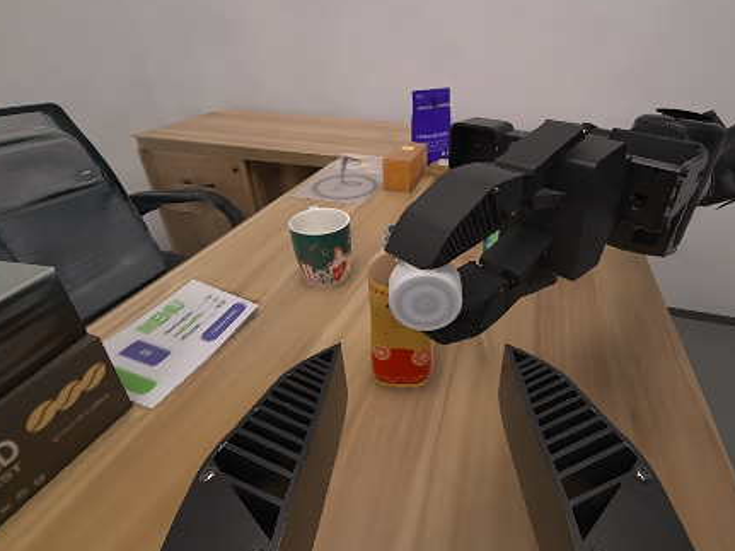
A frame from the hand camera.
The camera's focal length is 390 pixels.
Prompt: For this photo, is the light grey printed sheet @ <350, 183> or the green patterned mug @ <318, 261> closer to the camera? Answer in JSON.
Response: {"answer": "green patterned mug"}

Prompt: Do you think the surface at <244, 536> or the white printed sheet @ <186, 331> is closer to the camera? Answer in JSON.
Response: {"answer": "surface at <244, 536>"}

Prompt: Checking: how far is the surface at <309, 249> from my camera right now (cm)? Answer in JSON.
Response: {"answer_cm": 57.4}

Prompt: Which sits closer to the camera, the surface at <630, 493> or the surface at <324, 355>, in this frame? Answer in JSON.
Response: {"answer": "surface at <630, 493>"}

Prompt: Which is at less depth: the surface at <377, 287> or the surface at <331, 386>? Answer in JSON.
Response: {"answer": "surface at <331, 386>"}

